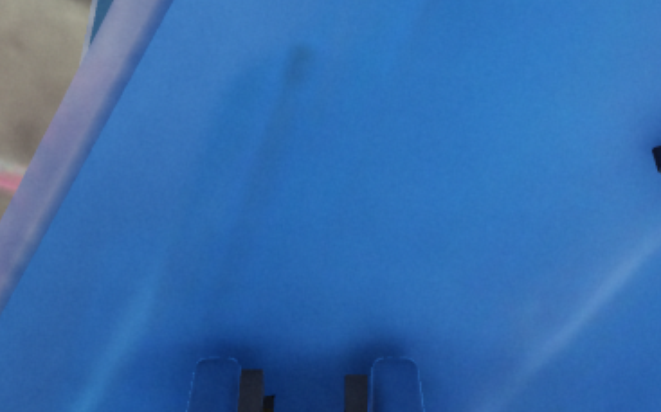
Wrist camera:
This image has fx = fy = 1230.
- What's the spatial distance between the point at x=400, y=373 and the point at x=251, y=385? Measure in mm. Return JSON.
- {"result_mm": 13}
- depth of the point at x=395, y=382
Measure in mm. Return JSON.
- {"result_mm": 108}
- what is distance of the point at x=256, y=398 to the camera
Measure in mm. Return JSON.
- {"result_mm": 108}
